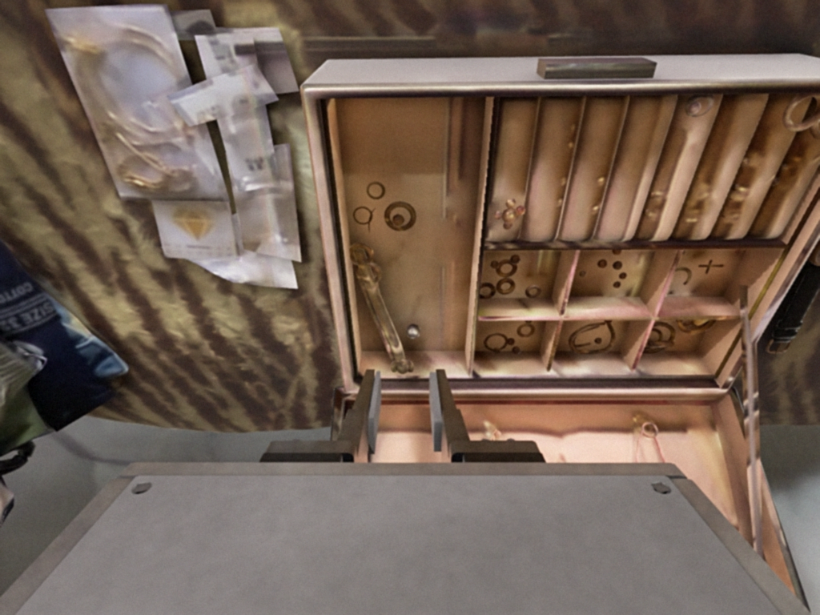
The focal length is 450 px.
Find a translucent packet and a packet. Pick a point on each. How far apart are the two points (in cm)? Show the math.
Translucent packet: at (255, 155), depth ≈ 20.8 cm
Packet: at (208, 232), depth ≈ 23.4 cm
Offset in the image plane ≈ 4.6 cm
Depth offset = 23.4 − 20.8 = 2.6 cm
Distance = √(offset in the image plane² + depth offset²) = √(4.6² + 2.6²) = 5.3 cm
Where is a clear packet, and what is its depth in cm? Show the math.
Position in the image: (264, 207)
Edge pixels: (235, 208), (295, 202)
Size in the image = √((295 − 235)² + (208 − 202)²) = 60 px
Actual size ≈ 3.1 cm
Distance = focal length × actual size ÷ size in the image = 450 × 3.1 ÷ 60 = 23.2 cm
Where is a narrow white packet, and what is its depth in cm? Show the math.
Position in the image: (215, 96)
Edge pixels: (177, 111), (266, 81)
Size in the image = √((266 − 177)² + (111 − 81)²) = 94 px
Actual size ≈ 4.2 cm
Distance = focal length × actual size ÷ size in the image = 450 × 4.2 ÷ 94 = 20.1 cm
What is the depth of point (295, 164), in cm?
21.8
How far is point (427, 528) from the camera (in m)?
0.100
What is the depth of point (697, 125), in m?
0.159
